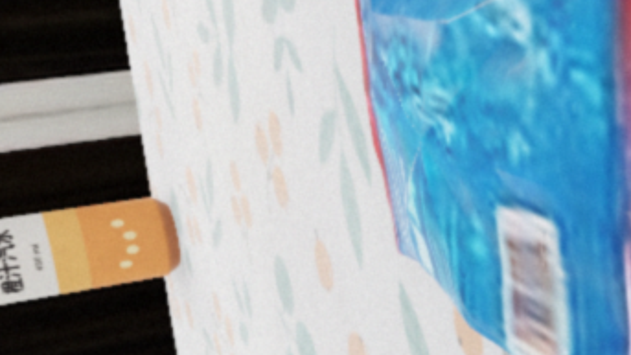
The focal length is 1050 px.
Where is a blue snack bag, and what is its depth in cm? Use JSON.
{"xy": [516, 219], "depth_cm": 23.1}
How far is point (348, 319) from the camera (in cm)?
44.6
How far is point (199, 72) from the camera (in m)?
0.618
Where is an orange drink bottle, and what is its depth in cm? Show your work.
Pixel: (137, 251)
Edge pixels: (36, 213), (47, 296)
Apparent span = √((47 - 36)² + (296 - 213)²) = 84 px
Real span ≈ 6.2 cm
Distance from the camera = focal length · real span / apparent span = 1050 · 6.2 / 84 = 77.5 cm
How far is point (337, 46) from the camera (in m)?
0.386
